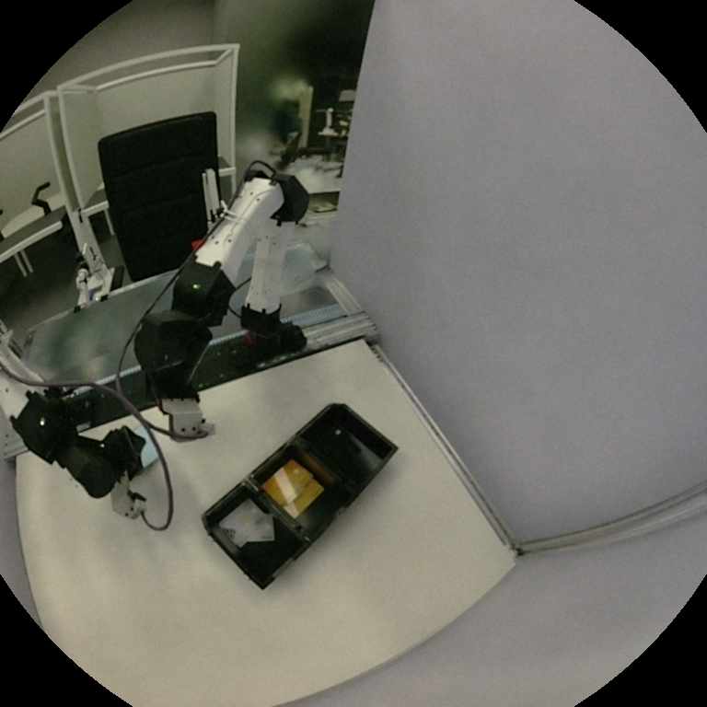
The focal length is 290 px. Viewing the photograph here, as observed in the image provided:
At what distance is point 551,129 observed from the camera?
0.24 m

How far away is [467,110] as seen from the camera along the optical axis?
34.1cm

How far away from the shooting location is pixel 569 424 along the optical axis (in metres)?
0.37

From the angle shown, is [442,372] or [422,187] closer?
[422,187]

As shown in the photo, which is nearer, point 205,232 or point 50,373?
point 50,373

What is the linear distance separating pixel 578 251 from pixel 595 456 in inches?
12.64

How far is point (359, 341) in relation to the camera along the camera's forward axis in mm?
790

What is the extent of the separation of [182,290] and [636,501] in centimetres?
77.0

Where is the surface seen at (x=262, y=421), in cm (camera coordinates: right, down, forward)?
(-20.0, 14.9, 60.1)

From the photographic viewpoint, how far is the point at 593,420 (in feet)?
1.08

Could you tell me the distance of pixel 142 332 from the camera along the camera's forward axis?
0.29m

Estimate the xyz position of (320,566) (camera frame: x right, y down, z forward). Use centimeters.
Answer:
(-6.1, 39.7, 43.0)

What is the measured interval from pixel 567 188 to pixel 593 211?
1.92 inches

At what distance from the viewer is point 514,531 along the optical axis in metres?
0.53

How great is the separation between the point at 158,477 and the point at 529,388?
749 mm

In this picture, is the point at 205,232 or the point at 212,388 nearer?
the point at 212,388

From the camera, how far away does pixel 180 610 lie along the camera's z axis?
311 millimetres
